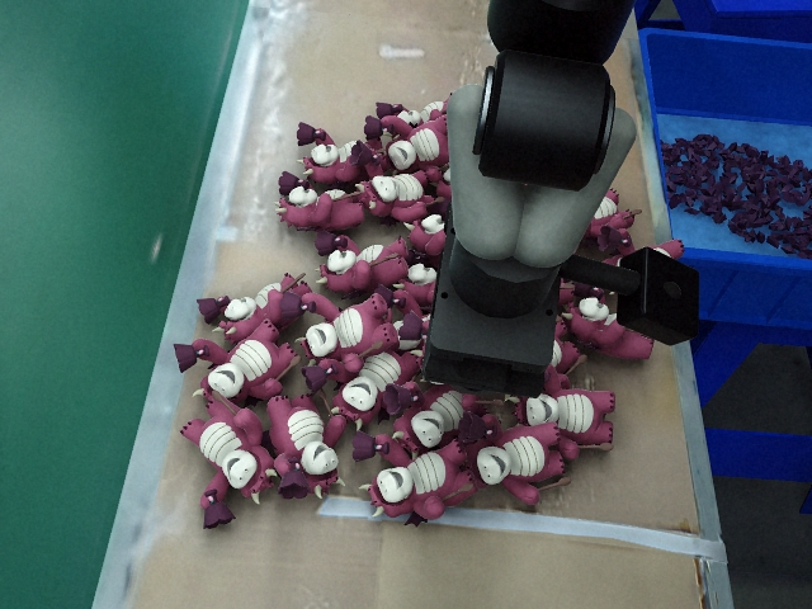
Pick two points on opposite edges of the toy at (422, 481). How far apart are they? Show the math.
Physical size ≈ 7.4 cm
Edge pixels: (374, 477), (478, 486)
Apparent size = √((478 - 374)² + (486 - 477)²) = 104 px
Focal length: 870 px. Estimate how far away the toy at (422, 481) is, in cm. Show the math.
Depth = focal length · physical size / apparent size = 870 · 7.4 / 104 = 61.9 cm
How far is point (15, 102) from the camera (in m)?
0.86
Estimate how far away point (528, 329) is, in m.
0.47
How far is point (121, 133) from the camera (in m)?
0.85
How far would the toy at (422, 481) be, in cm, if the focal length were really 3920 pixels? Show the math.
Depth = focal length · physical size / apparent size = 3920 · 7.4 / 104 = 278.9 cm
